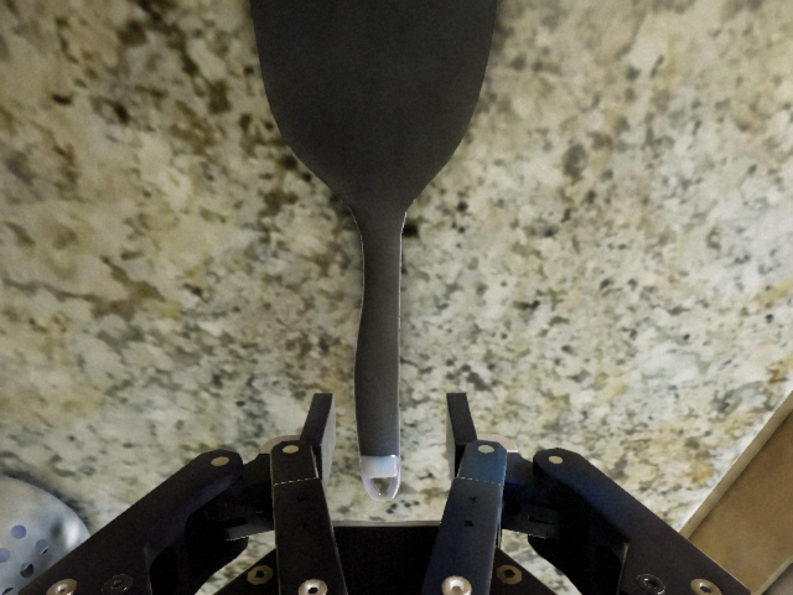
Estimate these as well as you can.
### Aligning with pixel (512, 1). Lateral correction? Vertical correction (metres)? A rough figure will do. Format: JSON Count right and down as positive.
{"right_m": 0.05, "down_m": -0.15}

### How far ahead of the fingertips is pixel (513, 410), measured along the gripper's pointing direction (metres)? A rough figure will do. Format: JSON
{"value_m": 0.10}

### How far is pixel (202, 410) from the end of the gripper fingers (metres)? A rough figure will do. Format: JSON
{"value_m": 0.15}

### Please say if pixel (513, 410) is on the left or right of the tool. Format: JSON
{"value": "right"}

